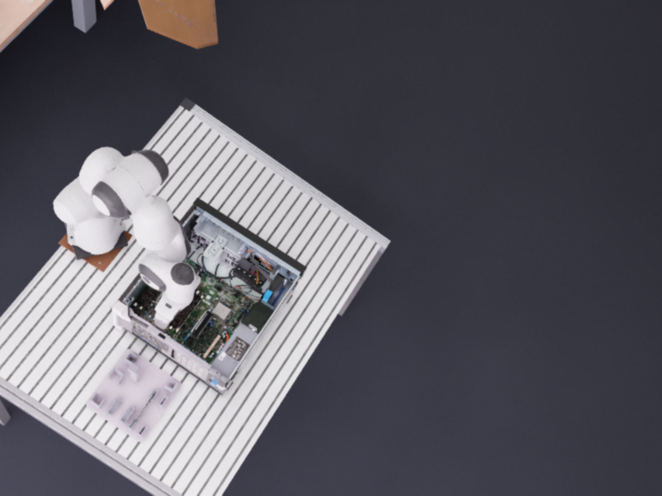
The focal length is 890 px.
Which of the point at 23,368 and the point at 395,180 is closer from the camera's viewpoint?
the point at 23,368

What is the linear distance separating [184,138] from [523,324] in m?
1.801

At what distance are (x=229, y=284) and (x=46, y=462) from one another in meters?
1.107

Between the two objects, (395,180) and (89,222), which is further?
(395,180)

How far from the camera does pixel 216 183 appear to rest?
123.92 inches

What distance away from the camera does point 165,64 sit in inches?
165.67

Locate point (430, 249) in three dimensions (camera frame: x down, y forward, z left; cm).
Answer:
(0.5, 410.5, -45.8)

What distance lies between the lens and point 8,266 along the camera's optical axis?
3.690 metres

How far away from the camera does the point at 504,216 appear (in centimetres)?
425.1

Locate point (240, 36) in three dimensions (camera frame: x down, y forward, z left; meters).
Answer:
(-1.029, 4.351, 0.442)

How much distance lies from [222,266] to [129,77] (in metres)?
1.519

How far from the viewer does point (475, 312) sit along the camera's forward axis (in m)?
4.025

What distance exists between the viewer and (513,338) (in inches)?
157.99

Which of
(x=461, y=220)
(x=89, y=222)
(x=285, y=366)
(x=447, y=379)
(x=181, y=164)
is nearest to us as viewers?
(x=89, y=222)

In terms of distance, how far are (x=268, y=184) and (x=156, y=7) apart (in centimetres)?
108.4

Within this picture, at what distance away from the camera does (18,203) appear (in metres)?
3.804

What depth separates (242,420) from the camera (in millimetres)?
2843
